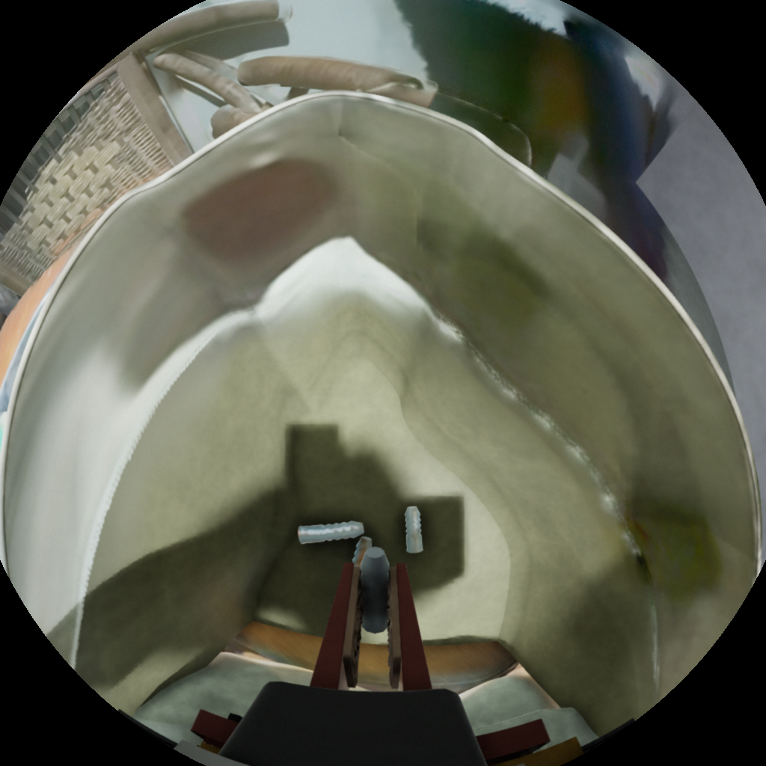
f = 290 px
<question>The wall plug seen at (417, 542) is on the left or the right of the end effector?
(1) right (2) left</question>
<answer>1</answer>
<question>From the tips of the fingers, how far forward along the approach axis is the wall plug seen at (417, 542)?
(1) 41 mm (2) 26 mm</question>
<answer>1</answer>
